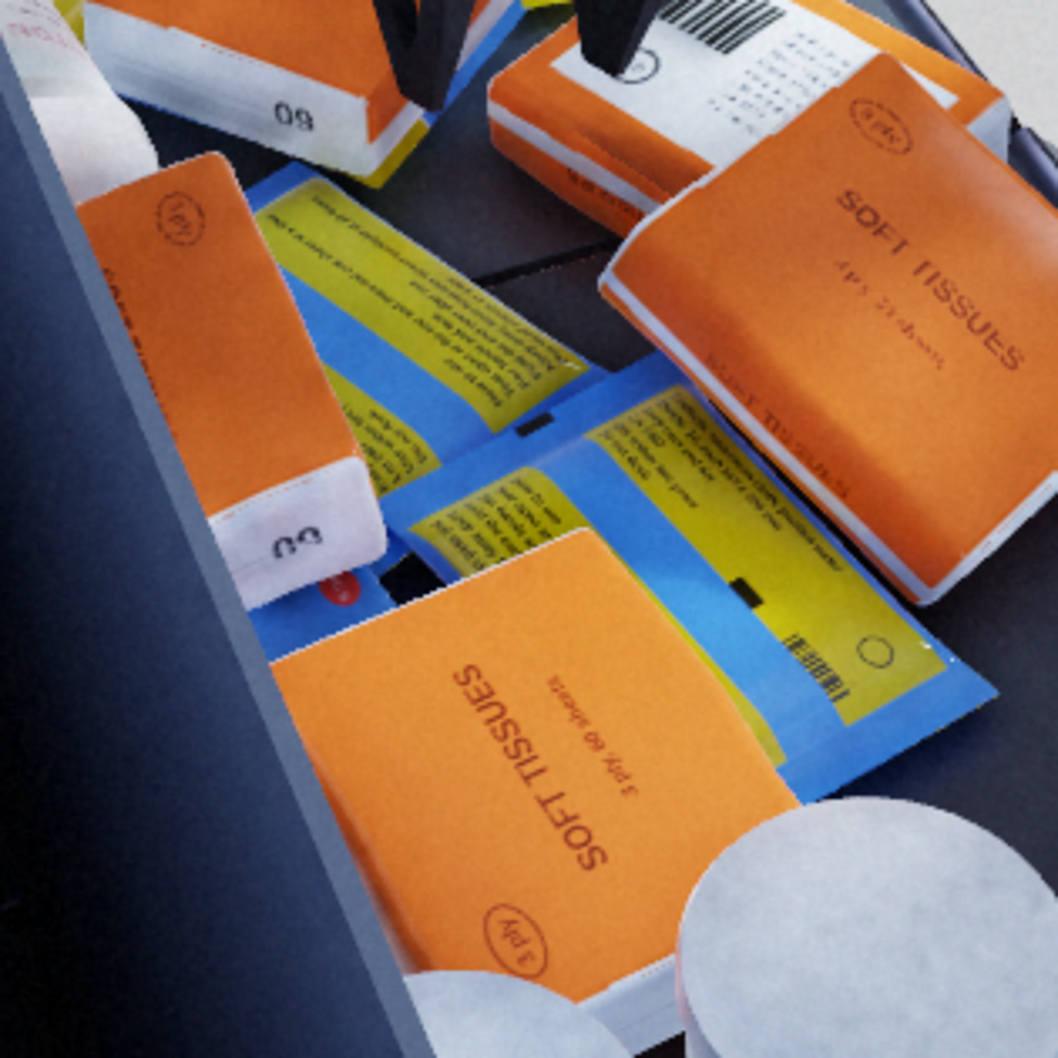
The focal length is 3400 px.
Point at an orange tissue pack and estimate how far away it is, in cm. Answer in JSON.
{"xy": [918, 441], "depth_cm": 78.7}
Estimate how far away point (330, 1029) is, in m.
0.388
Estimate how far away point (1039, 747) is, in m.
0.770
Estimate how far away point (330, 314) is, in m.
0.866
